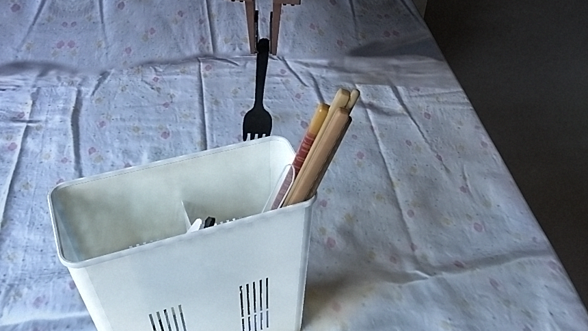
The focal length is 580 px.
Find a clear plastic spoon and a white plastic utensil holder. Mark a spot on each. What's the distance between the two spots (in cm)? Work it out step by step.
Clear plastic spoon: at (288, 175), depth ≈ 33.7 cm
White plastic utensil holder: at (102, 271), depth ≈ 32.4 cm
Difference across the image ≈ 11.6 cm
Depth difference = 33.7 - 32.4 = 1.3 cm
Total distance = √(difference across the image² + depth difference²) = √(11.6² + 1.3²) = 11.7 cm
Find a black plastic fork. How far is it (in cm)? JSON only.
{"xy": [256, 120], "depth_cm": 56.2}
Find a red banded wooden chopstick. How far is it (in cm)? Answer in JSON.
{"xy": [305, 143], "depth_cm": 33.3}
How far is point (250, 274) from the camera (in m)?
0.39
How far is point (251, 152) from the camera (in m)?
0.39
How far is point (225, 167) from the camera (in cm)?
39.2
